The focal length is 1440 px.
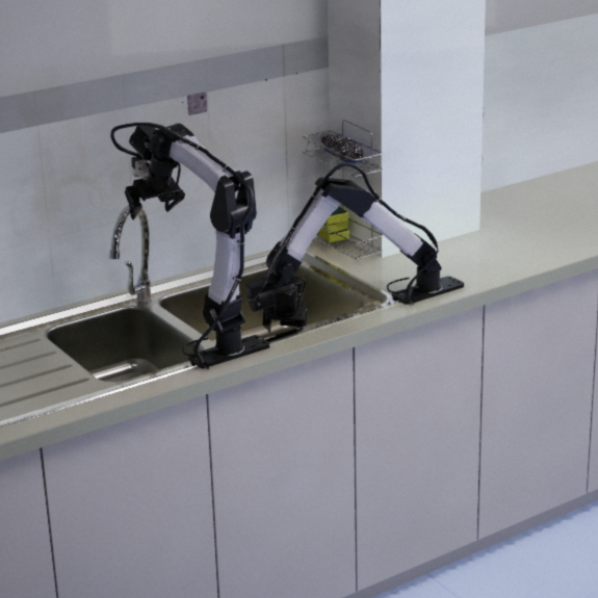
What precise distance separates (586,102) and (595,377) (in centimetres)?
97.3

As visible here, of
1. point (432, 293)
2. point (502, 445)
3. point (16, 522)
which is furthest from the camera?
point (502, 445)

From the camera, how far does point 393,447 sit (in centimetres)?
386.2

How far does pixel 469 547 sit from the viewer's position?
167.76 inches

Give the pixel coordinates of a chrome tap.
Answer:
[144, 281]

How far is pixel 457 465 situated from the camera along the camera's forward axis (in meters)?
4.027

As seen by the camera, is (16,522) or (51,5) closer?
(16,522)

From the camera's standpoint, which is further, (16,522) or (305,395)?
(305,395)

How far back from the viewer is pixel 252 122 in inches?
156.22

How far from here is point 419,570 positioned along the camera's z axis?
4.169 metres

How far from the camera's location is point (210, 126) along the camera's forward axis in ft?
12.782

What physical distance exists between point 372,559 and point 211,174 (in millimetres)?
1252

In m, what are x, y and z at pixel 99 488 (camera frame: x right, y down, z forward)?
(-0.465, 0.441, 3.355)

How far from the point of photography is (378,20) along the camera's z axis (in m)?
3.806

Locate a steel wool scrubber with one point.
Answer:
(342, 144)

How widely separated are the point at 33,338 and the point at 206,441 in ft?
1.772

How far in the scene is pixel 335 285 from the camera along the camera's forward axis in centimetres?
393.4

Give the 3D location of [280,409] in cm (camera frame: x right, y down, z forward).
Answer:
(-4.7, 27.5, 359.1)

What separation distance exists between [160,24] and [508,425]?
1480 mm
